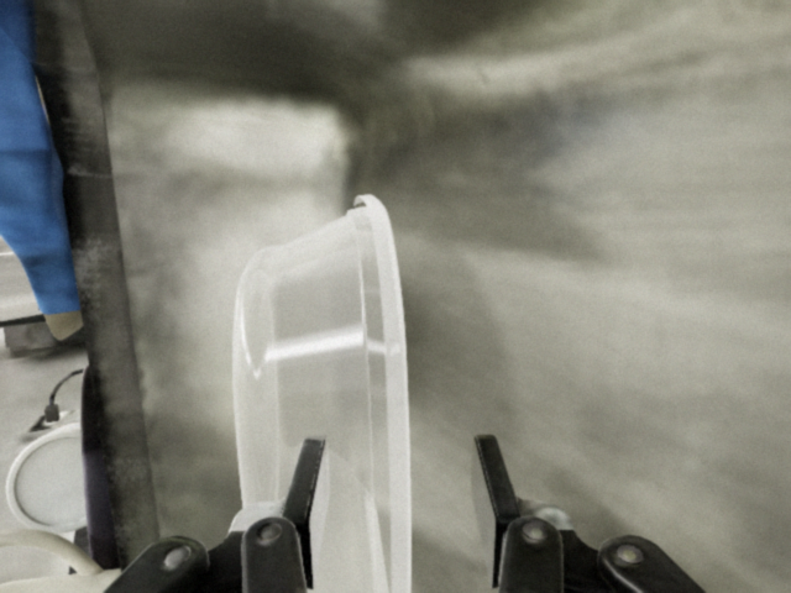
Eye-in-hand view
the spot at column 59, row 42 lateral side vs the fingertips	Left
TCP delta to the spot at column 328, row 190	3.6 cm left, 6.8 cm up, 13.3 cm forward
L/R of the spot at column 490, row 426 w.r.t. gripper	Right
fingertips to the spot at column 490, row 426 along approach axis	2.9 cm
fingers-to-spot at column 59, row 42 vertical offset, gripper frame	12.2 cm up
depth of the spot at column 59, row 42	15.1 cm
